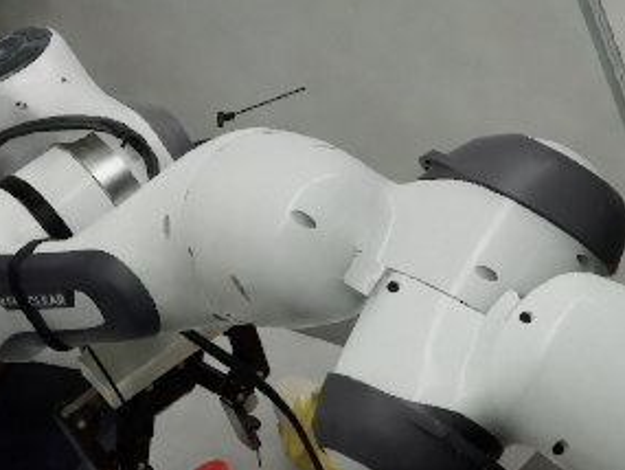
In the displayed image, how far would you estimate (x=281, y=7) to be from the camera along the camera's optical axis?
12.392ft

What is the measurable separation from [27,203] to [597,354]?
1.698 feet

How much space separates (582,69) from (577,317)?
63.9 cm

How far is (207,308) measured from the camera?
10.431 feet

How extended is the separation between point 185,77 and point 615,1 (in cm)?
49.4

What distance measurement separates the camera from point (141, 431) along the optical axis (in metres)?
3.57

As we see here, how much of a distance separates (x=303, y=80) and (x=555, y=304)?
86.9 cm

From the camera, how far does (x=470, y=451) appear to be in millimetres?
3015

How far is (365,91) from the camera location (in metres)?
3.77

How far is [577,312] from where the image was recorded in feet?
9.73

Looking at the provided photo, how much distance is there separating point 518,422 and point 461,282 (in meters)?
0.09

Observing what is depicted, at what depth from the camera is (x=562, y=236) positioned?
9.998 ft

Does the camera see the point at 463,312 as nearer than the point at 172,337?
Yes

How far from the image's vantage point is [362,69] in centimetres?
375.9

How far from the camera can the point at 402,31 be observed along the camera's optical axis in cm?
369.7

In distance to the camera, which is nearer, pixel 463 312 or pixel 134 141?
pixel 463 312

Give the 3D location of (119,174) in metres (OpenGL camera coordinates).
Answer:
(-0.115, 0.036, -3.367)

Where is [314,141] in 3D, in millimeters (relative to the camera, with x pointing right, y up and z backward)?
(1, 52, -3129)

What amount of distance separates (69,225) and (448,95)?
0.44 meters

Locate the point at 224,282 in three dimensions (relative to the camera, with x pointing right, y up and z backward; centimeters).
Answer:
(-4.9, -2.6, -311.6)
